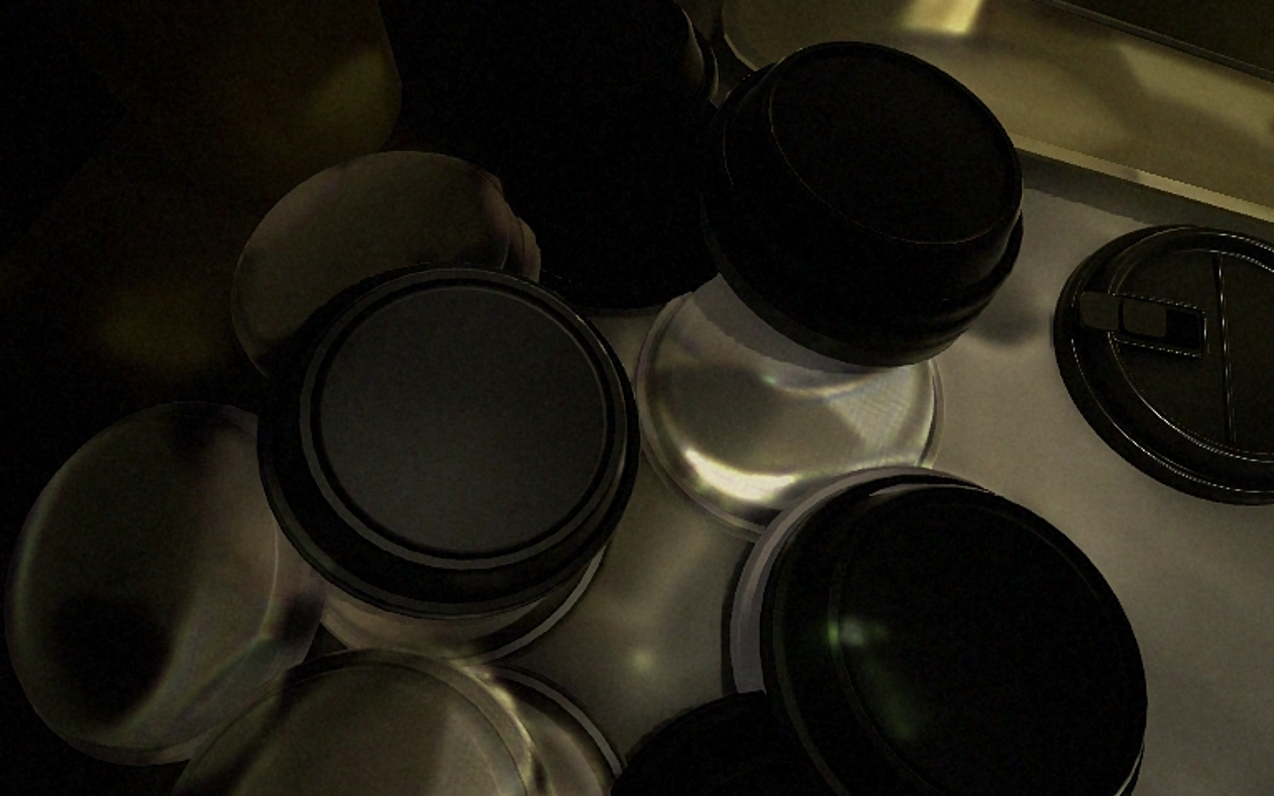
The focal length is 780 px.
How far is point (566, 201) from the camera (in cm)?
23.3
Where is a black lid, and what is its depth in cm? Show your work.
Location: (450, 415)
Edge pixels: (257, 441), (641, 441)
Size in the image = 641 - 257 = 384 px
Real size ~ 9.1 cm
Distance from the camera = focal length * real size / size in the image = 780 * 9.1 / 384 = 18.5 cm
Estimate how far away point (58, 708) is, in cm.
18.7
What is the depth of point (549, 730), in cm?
18.5
